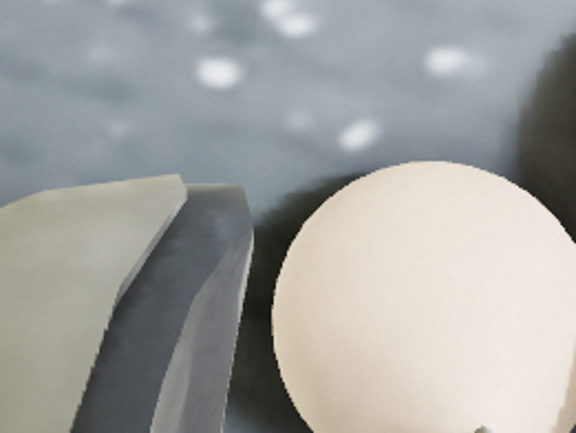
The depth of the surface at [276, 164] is 111 mm.
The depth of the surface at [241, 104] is 110 mm.
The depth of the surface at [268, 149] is 111 mm.
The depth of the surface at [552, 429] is 85 mm.
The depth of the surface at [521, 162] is 111 mm.
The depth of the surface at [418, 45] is 109 mm.
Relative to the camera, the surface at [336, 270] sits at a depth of 91 mm.
